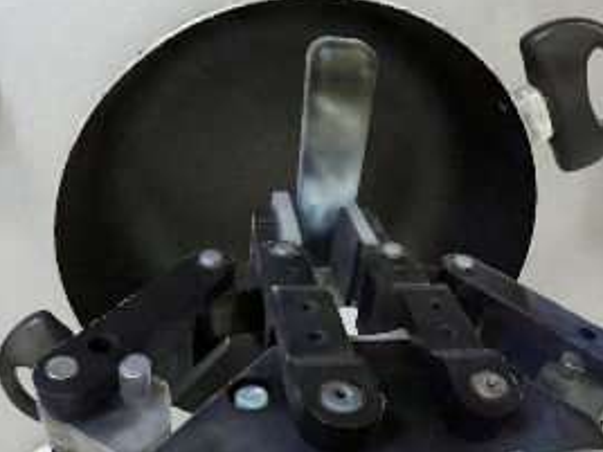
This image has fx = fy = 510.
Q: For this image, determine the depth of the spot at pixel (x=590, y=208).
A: about 39.2 cm
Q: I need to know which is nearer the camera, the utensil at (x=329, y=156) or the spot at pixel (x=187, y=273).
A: the spot at pixel (x=187, y=273)
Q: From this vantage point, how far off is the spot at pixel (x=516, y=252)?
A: about 27.2 cm
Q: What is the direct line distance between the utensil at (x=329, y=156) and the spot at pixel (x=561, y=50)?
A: about 14.2 cm
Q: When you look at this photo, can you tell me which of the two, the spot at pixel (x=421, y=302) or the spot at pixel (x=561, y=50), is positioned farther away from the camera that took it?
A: the spot at pixel (x=561, y=50)
